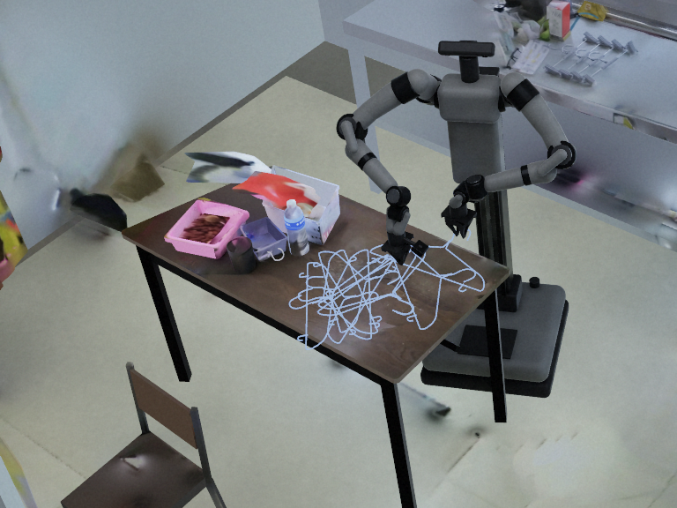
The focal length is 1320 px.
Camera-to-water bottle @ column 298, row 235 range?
4.48 m.

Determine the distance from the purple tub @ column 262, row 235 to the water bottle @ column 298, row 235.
0.21 m.

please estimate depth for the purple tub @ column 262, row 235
4.65 m.

